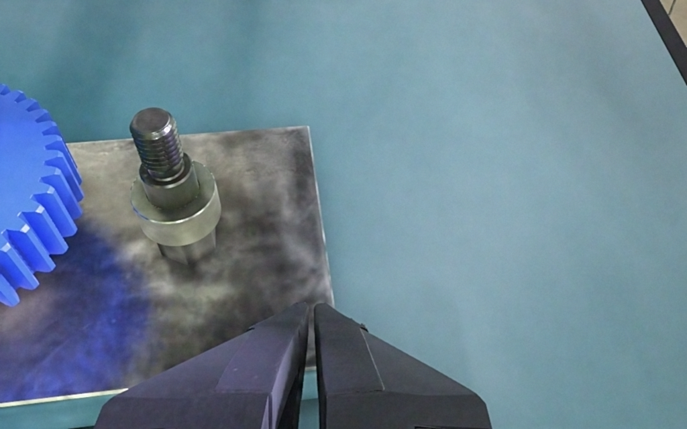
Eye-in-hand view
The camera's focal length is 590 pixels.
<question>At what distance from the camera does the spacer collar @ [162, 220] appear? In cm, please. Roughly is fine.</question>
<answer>17 centimeters</answer>
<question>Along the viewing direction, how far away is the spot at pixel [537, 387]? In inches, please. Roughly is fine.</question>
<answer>8 inches</answer>
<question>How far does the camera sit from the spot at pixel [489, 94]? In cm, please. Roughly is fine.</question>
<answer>28 centimeters</answer>
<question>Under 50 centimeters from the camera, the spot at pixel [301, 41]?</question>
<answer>yes</answer>
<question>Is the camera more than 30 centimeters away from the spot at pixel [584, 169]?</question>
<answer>no</answer>
